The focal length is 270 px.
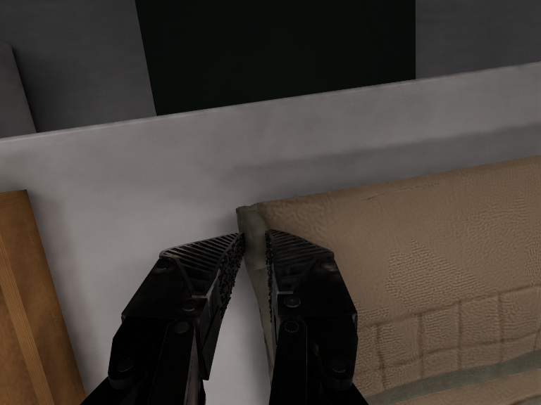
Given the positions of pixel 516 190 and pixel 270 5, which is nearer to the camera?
pixel 516 190

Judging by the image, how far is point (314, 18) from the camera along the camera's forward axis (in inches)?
22.89

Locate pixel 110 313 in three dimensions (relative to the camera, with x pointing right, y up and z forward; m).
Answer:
(-0.108, -0.075, 0.181)

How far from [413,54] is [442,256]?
0.627m

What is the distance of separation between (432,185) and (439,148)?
1.61 inches

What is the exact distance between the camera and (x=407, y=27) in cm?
60.7

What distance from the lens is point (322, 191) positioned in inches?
7.14

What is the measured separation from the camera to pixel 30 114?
0.833 metres

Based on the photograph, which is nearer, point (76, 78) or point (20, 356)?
point (20, 356)

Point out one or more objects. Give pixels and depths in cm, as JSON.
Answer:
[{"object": "wooden tray", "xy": [18, 249], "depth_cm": 15.1}]

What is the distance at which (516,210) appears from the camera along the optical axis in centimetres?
17.1

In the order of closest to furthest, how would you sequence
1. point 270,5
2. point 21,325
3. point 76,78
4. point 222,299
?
point 222,299, point 21,325, point 270,5, point 76,78

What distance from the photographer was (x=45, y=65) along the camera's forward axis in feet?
2.695

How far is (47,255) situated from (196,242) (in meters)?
0.117

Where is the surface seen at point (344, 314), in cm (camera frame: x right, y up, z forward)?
(2.2, -3.3, 7.9)

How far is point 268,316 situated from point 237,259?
53 millimetres

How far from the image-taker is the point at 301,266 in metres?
0.102

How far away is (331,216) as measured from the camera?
6.12 inches
